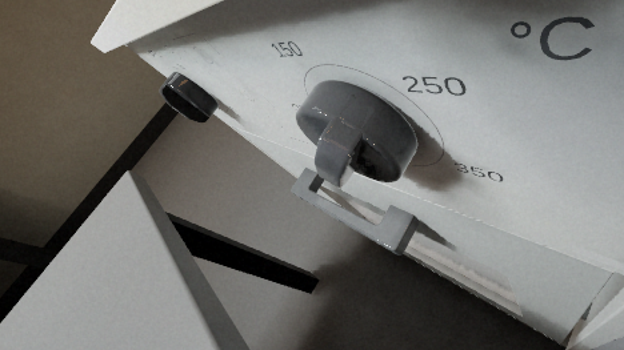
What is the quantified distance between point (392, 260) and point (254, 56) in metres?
0.544

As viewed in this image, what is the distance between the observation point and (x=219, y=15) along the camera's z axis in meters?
0.086

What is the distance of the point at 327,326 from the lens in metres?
0.575

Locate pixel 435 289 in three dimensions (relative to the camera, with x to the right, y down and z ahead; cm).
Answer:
(22.7, 20.6, 48.6)

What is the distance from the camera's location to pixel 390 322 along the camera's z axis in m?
0.506

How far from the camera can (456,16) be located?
0.039 meters

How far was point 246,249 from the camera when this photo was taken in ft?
1.626

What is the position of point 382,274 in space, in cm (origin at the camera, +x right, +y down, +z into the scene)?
(14.8, 20.3, 55.7)

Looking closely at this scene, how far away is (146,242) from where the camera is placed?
0.842 feet

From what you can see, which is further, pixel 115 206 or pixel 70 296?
pixel 115 206

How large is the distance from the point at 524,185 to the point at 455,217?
6.3 centimetres

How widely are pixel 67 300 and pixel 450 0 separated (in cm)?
39.2

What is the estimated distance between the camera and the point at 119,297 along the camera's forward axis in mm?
235

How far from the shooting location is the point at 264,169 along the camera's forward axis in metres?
0.997

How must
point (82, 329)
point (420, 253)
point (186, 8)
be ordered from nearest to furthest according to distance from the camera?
point (186, 8) < point (82, 329) < point (420, 253)

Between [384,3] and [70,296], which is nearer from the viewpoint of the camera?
[384,3]

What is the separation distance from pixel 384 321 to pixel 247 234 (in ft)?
1.637
